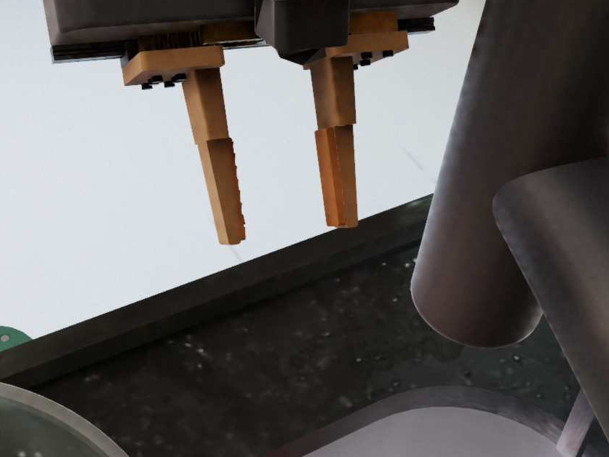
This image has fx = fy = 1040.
<question>checking depth order, the point at (61, 39) or the point at (570, 297) nearer the camera?</question>
<answer>The point at (570, 297) is nearer.</answer>
<question>What's the depth to the point at (536, 180)?</question>
<answer>19.6 cm, roughly.</answer>
<question>In this image, which is closer: the point at (530, 30) or the point at (324, 84)?</question>
<answer>Looks like the point at (530, 30).</answer>
<question>Camera distance of the point at (415, 10)?</question>
<answer>I'd estimate 37.1 cm.</answer>
<question>What's the distance to the point at (335, 157) from the camera position?</question>
<answer>Looks like 36.5 cm.</answer>
